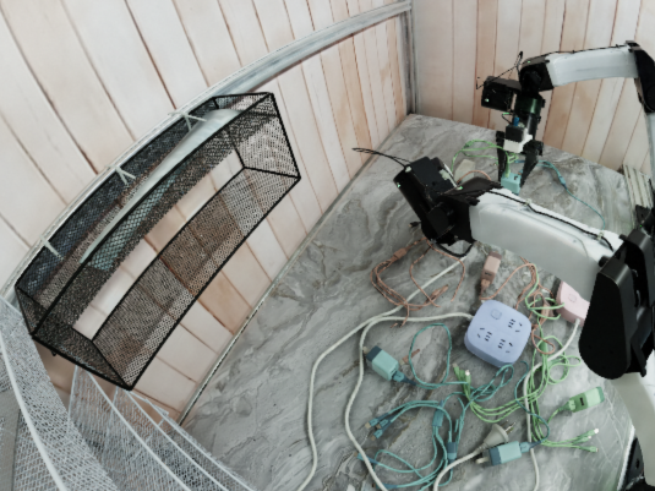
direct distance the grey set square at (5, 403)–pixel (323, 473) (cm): 41.4
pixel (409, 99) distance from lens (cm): 101.8
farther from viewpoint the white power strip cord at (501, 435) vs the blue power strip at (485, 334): blue power strip
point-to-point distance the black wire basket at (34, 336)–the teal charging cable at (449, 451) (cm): 49.8
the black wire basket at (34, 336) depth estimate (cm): 17.7
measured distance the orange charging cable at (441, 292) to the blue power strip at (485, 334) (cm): 11.8
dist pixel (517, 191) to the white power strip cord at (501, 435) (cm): 47.3
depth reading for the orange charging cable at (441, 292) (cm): 55.2
